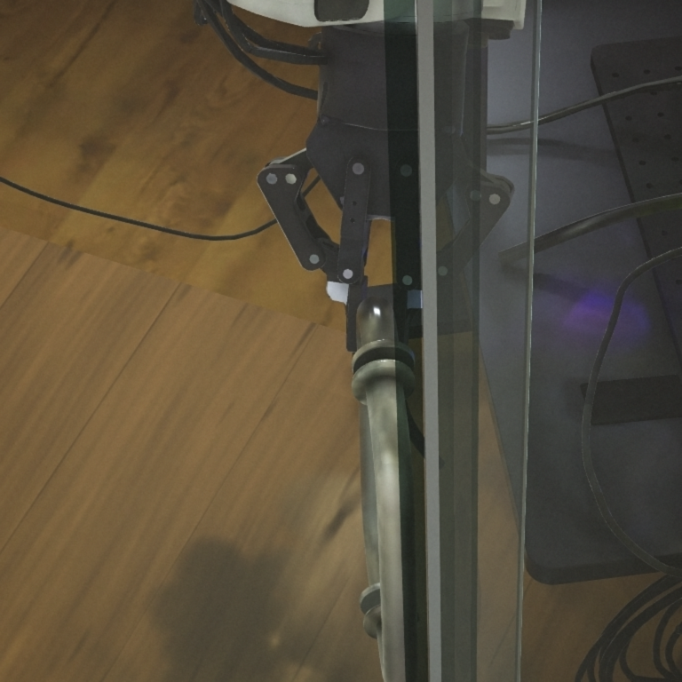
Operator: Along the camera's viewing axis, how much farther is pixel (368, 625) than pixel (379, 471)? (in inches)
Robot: Approximately 6.8 inches.
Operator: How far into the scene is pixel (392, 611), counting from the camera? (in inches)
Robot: Roughly 47.3 inches.
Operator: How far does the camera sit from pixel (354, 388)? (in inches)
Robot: Somewhere near 45.5 inches.
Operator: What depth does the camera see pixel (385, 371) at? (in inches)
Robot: The depth is 45.2 inches.
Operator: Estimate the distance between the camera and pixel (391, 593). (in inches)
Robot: 46.8 inches or so.
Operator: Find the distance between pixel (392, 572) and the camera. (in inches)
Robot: Maybe 46.2 inches.
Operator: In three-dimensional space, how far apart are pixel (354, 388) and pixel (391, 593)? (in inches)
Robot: I'd say 4.4 inches.
